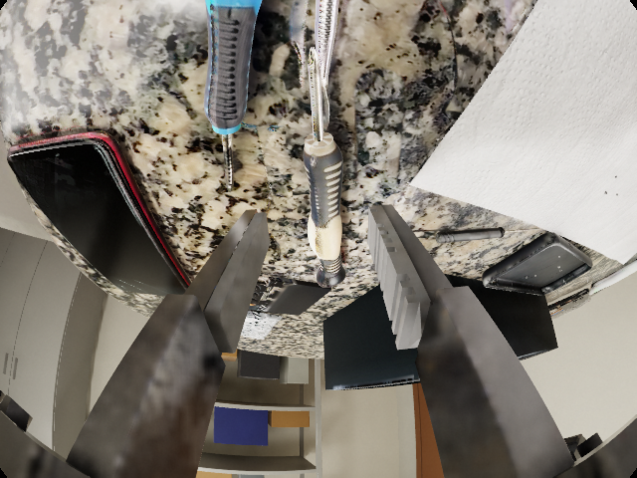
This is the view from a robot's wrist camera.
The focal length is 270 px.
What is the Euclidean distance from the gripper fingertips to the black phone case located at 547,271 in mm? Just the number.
239
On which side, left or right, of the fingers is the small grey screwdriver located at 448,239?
right
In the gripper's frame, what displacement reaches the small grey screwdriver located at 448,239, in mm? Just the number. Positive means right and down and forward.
(67, 26, 41)
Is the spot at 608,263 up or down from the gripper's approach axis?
down
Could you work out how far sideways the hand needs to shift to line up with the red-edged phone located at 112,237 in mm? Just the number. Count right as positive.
-114
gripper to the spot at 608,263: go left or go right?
right
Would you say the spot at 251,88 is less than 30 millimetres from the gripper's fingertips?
no
